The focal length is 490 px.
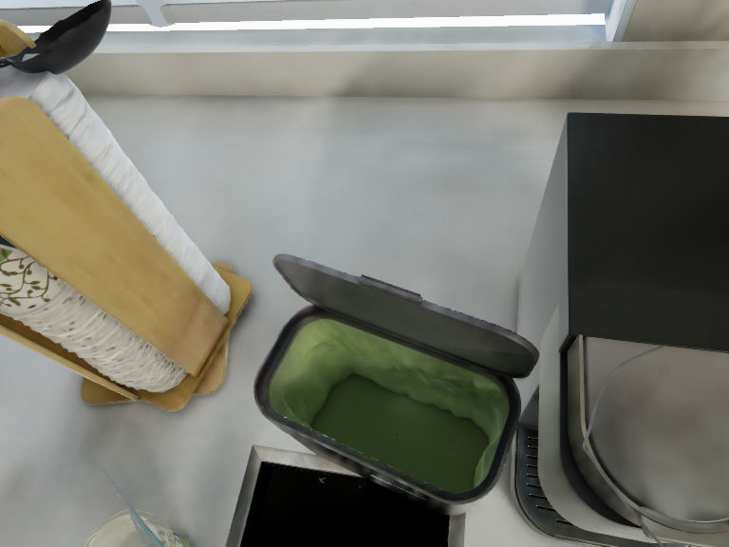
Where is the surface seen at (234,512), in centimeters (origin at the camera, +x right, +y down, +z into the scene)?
(-16.8, 31.0, 63.4)

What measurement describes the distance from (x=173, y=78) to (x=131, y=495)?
0.81 m

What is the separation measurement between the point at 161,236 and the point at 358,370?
308 mm

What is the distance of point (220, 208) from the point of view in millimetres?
893

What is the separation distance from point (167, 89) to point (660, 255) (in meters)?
1.02

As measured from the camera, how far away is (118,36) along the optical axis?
102.8 cm

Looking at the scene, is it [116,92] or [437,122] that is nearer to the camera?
[437,122]

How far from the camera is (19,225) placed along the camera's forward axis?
40.3cm

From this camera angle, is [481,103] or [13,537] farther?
[481,103]

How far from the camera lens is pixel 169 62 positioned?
995 mm

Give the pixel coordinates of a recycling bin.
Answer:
(412, 381)

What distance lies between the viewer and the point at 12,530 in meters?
0.66

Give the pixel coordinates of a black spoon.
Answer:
(67, 54)

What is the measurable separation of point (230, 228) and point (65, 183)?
43.8cm

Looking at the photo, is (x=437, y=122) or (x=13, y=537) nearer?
(x=13, y=537)

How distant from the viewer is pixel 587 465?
32.5 cm

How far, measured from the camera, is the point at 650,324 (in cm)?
35.2

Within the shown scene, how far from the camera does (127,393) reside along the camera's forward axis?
0.68 metres

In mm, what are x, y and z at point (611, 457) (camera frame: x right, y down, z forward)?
(159, 118, 314)
